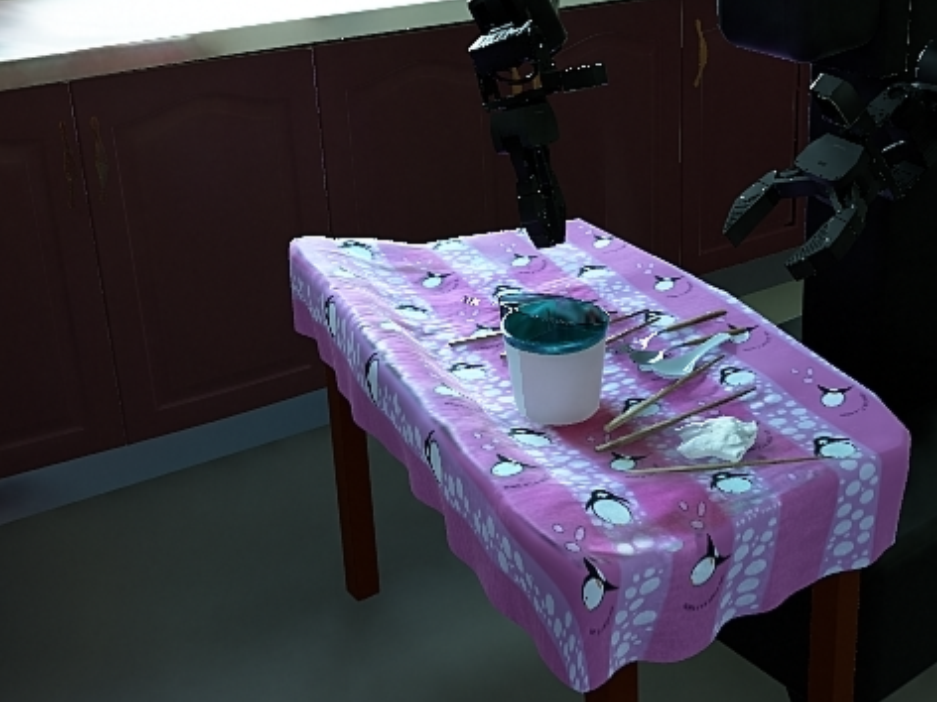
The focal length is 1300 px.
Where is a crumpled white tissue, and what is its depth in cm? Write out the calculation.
Location: (717, 437)
Edges: (681, 436), (753, 440)
Apparent size = sqrt((753 - 681)^2 + (440 - 436)^2) = 72 px
Physical size ≈ 8.4 cm
Distance from the camera = focal length * physical size / apparent size = 1300 * 8.4 / 72 = 151.7 cm
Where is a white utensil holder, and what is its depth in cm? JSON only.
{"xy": [531, 326], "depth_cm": 142.2}
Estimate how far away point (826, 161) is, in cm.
141.2
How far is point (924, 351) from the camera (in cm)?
193.0
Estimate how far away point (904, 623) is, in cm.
166.5
